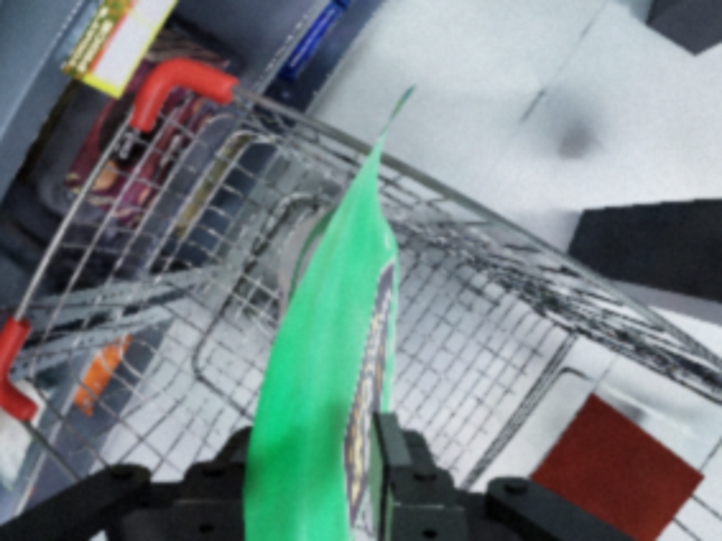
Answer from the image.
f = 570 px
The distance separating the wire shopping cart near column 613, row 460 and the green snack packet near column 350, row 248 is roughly 498mm.
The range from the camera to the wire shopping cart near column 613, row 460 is 517mm.
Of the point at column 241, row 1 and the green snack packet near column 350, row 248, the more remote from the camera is the point at column 241, row 1.
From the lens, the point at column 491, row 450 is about 676mm away.
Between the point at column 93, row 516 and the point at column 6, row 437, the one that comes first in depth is the point at column 93, row 516.
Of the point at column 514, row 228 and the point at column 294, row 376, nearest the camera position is the point at column 294, row 376.
